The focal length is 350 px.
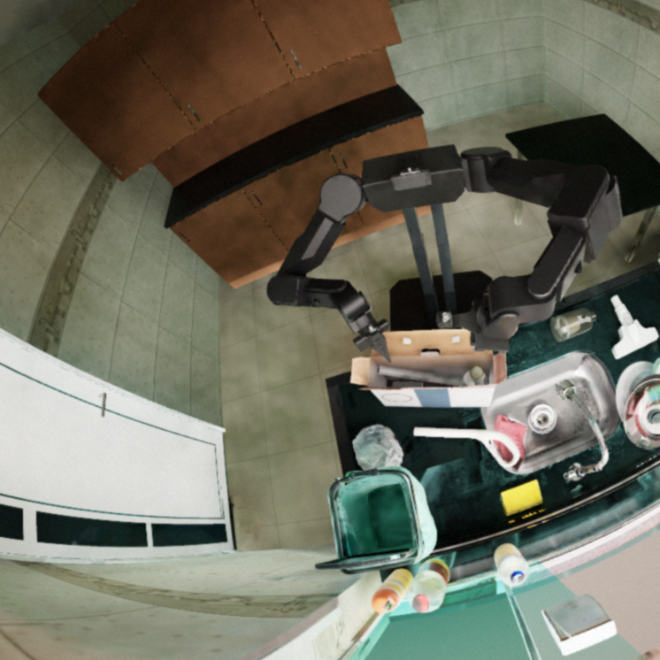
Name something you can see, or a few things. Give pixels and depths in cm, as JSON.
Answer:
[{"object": "clear plastic bag", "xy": [368, 452], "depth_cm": 91.1}, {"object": "blue-capped bottle", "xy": [510, 555], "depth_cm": 53.8}, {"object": "bin", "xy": [345, 566], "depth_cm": 49.2}, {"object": "yellow sponge", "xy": [521, 494], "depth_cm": 78.8}]

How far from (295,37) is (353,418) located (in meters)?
1.726

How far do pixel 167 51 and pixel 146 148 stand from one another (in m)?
0.593

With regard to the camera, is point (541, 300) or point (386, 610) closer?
point (541, 300)

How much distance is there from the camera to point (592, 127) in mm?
1396

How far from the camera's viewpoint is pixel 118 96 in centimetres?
129.5

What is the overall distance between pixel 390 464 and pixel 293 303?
532 mm

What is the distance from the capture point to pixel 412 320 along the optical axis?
188.3cm

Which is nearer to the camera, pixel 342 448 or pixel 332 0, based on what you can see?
pixel 342 448

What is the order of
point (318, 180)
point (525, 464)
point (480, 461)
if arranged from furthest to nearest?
point (318, 180)
point (525, 464)
point (480, 461)

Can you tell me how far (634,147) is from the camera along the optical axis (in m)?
1.238

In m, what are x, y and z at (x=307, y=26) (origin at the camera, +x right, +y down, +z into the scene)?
(-0.112, -1.453, 1.224)

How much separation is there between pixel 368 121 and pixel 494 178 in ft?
4.633

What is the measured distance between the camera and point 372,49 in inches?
53.74

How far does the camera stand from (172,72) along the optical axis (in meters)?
1.279

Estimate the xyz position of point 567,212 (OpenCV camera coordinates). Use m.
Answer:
(0.393, -0.195, 0.461)

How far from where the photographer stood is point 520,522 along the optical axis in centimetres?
70.7

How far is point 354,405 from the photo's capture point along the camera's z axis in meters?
1.114
